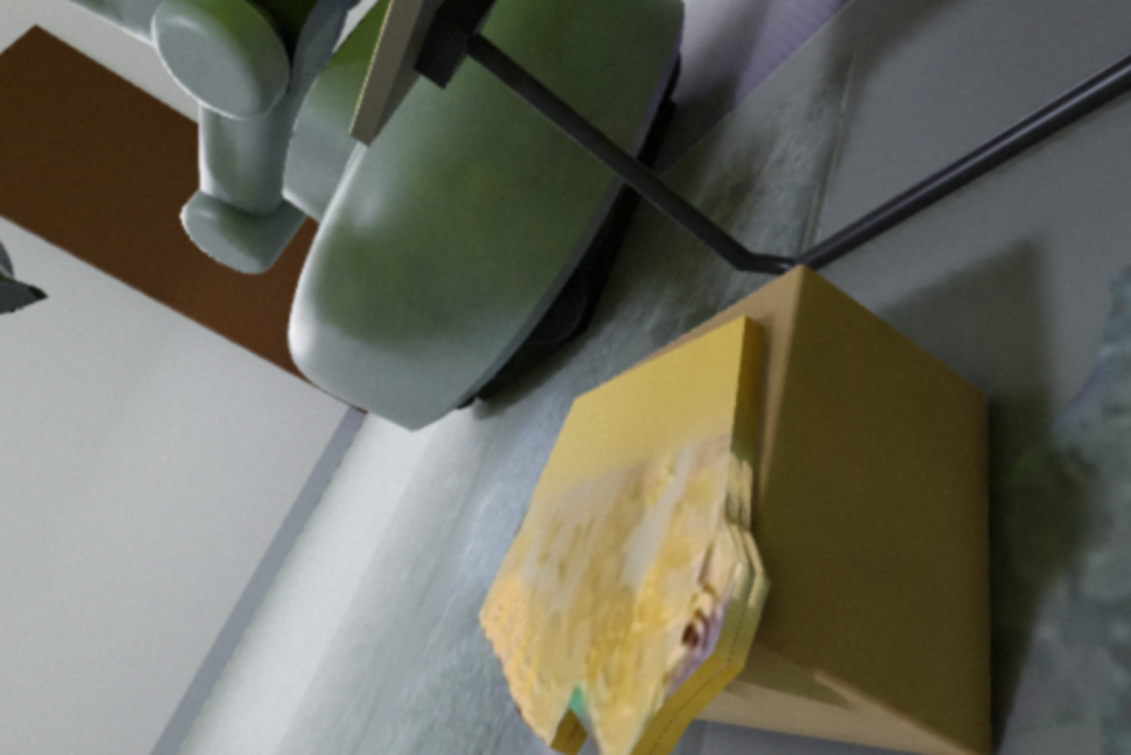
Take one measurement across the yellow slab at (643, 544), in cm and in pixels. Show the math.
Real span ≈ 12.9 cm
Endpoints: (553, 748), (746, 316)
Span in the image = √((746 − 553)² + (748 − 316)²) = 473 px
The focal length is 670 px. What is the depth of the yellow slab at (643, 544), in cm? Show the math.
Distance = focal length × real span / span in the image = 670 × 12.9 / 473 = 18.3 cm
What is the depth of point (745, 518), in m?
0.16
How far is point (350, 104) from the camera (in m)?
0.65
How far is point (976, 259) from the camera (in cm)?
25.6
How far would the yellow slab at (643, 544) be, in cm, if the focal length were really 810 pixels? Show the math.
Distance = focal length × real span / span in the image = 810 × 12.9 / 473 = 22.1 cm
